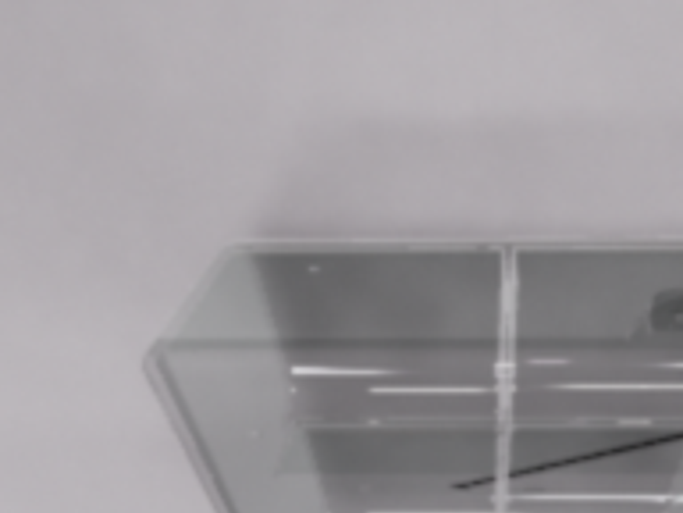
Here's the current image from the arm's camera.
The depth of point (62, 436) is 20.0cm.
Between point (8, 382) and point (229, 12), the distance is 13.1cm.
Of point (8, 382) and point (208, 183), the camera is closer to point (208, 183).
distance from point (634, 215) to point (62, 436) is roughly 18.3cm
From where the picture was taken, point (1, 325) is about 17.6cm away.
Judging by eye, point (229, 12) is 11.8cm from the camera.
